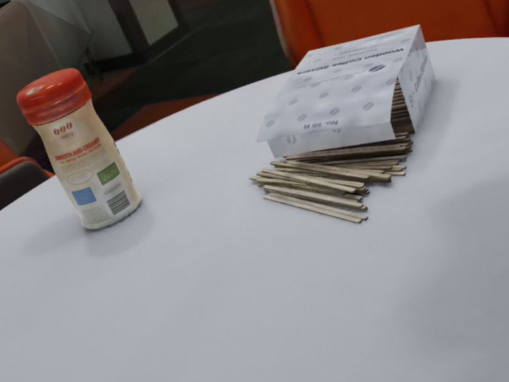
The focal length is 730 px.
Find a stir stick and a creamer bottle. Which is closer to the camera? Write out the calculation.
Stir stick: pixel (347, 218), depth ≈ 65.4 cm
Creamer bottle: pixel (83, 152), depth ≈ 79.2 cm
Compare the depths: 65.4 < 79.2
Closer to the camera: stir stick
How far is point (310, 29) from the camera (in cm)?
164.4
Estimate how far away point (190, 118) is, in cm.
106.0
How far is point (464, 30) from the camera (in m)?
1.671
